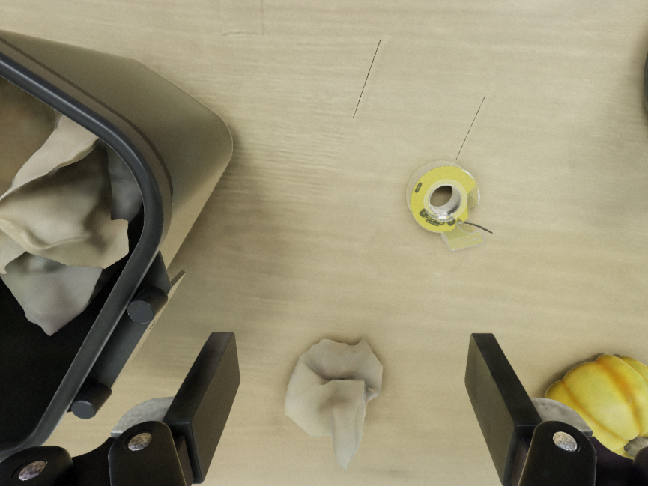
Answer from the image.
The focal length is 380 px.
the crumpled paper at pixel [337, 401] camera distance: 33.2cm
depth at the small yellow tape roll at pixel [416, 191]: 28.4cm
the surface at [359, 469] observed depth: 43.2cm
extra depth of the surface at [234, 443] over the surface at [631, 153]: 14.0cm
farther of the surface at [474, 72] and the surface at [547, 418]: the surface at [474, 72]
